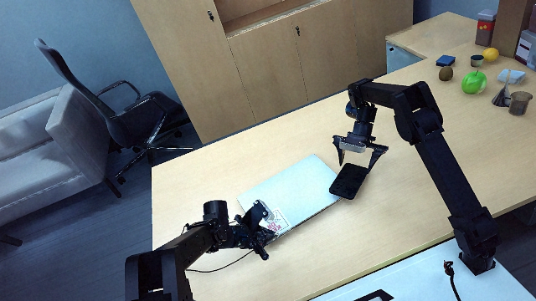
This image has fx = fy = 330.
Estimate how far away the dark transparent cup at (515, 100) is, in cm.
108.6
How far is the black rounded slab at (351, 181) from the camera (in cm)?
104.1
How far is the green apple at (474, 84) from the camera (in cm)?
121.5
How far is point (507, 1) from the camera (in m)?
1.25
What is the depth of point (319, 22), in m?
2.42
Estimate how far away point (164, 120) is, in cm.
237.2
